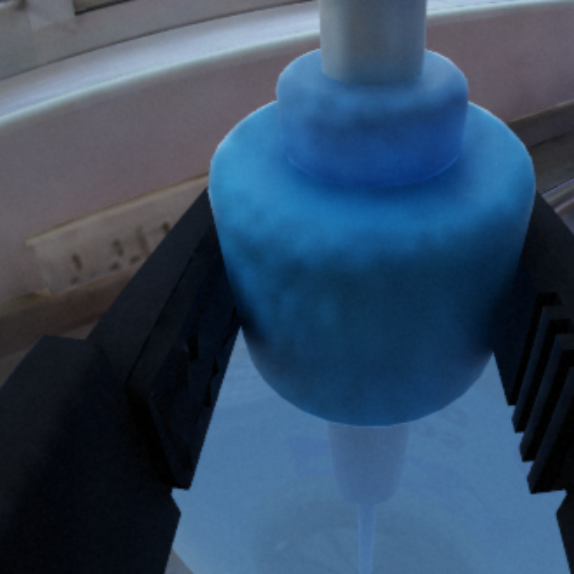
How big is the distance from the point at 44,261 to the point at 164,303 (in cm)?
35.7

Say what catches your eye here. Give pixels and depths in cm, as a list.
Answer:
- blue soap bottle (352, 392): 5.1 cm

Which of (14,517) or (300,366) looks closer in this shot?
(14,517)

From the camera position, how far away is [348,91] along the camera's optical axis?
39 millimetres

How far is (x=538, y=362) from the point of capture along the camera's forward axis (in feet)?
0.14

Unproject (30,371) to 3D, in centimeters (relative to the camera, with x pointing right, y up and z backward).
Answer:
(-1.8, -0.7, -3.2)

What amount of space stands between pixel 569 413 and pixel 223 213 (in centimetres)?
3.5

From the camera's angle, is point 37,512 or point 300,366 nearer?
point 37,512

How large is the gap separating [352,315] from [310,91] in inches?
0.77

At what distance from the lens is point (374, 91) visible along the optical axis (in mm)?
39

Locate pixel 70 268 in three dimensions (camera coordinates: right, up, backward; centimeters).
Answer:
(-17.2, 0.9, -37.1)

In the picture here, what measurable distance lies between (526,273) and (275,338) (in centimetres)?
2.6

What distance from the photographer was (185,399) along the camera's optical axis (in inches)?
1.79

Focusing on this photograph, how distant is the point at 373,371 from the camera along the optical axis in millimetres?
48

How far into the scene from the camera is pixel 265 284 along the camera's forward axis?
4.5 centimetres

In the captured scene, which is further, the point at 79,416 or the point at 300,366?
the point at 300,366

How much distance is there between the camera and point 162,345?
4.3cm

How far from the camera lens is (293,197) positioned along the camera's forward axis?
43 millimetres
